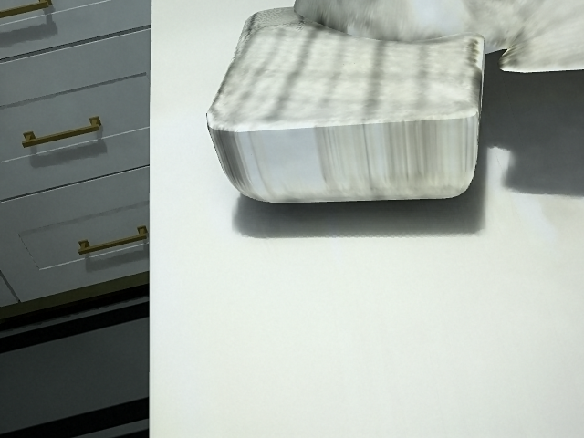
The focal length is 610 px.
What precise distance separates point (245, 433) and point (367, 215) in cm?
8.4

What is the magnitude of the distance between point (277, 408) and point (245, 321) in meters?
0.031

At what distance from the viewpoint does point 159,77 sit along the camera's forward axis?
317mm

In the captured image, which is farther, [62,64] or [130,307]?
[130,307]

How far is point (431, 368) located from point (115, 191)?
1.202 m

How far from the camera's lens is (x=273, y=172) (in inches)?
7.36

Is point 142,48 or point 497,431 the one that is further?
point 142,48

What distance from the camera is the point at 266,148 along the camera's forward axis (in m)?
0.181

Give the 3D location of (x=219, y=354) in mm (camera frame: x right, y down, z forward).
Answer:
(-20, 37, 166)

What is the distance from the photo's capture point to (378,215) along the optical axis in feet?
0.658

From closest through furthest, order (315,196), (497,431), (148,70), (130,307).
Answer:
(497,431), (315,196), (148,70), (130,307)

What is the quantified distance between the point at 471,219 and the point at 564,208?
2.8 centimetres

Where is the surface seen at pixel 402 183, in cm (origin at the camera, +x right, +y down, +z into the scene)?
(3.3, -1.0, 18.3)

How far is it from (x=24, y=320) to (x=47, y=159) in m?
0.537

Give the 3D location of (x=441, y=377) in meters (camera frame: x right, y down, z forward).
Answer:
(0.036, 0.038, 0.149)

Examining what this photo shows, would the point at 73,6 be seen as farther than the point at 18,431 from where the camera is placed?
No

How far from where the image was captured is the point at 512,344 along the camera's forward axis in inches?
6.02

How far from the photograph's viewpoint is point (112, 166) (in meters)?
1.244

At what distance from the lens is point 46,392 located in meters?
1.350

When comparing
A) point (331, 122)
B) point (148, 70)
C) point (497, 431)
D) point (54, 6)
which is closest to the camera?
point (497, 431)

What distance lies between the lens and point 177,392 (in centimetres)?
15.9

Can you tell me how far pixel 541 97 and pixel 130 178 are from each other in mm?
1116

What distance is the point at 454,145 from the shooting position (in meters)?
0.170
